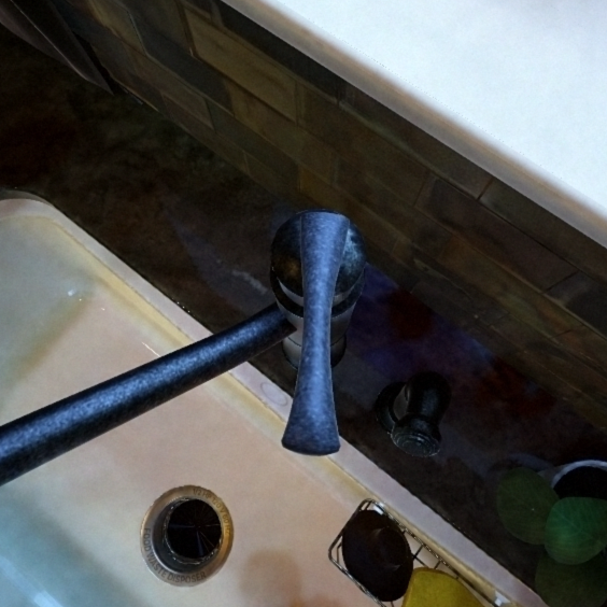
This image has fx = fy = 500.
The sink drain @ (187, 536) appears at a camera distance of 26.3 inches.
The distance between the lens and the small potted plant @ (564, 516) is 11.3 inches.
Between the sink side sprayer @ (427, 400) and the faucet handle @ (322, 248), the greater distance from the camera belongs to the sink side sprayer.
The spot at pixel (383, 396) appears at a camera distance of 16.9 inches.
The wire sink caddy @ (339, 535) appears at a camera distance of 18.8 inches.
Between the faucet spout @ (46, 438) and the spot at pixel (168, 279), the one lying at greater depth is the spot at pixel (168, 279).
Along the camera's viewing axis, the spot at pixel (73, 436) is 8.2 inches out.
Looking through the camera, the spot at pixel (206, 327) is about 18.0 inches away.
